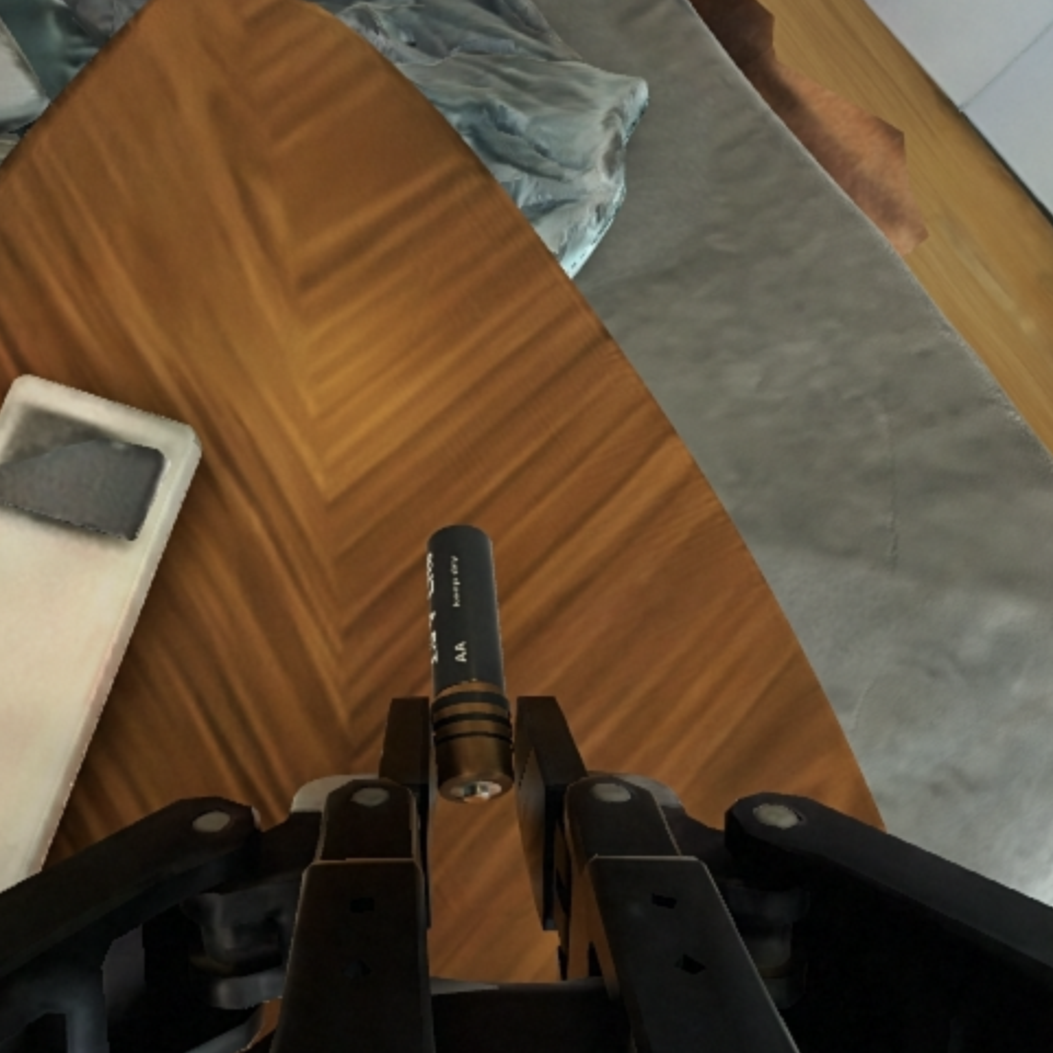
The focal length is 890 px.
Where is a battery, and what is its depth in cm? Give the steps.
Pixel: (469, 565)
Edge pixels: (450, 525), (480, 803)
Size in pixels = sqrt((480 - 450)**2 + (803 - 525)**2) = 280 px
True size ~ 5.3 cm
Depth = focal length * true size / size in pixels = 890 * 5.3 / 280 = 16.8 cm
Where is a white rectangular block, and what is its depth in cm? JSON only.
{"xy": [49, 544], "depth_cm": 20.4}
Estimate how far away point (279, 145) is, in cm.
26.7
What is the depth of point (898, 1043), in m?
0.097
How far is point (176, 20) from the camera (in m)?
0.270
